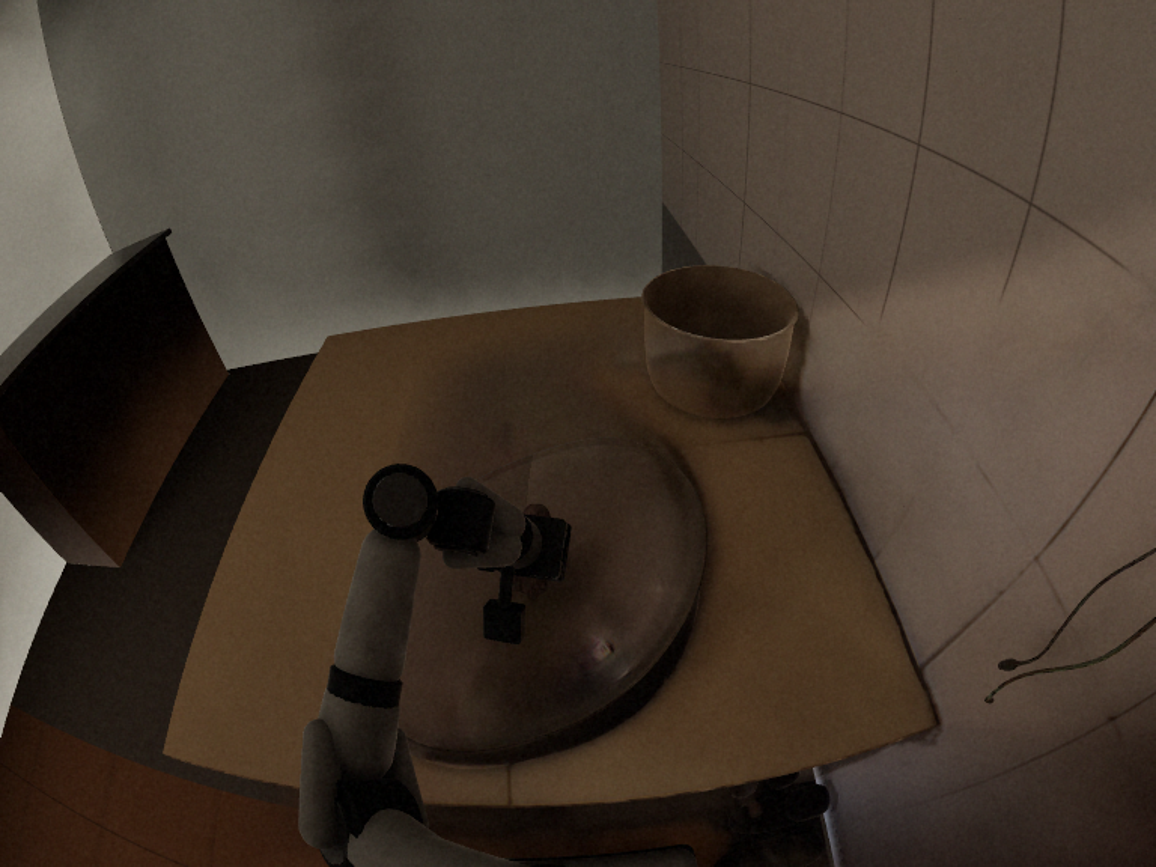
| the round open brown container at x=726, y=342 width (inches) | 11.5 |
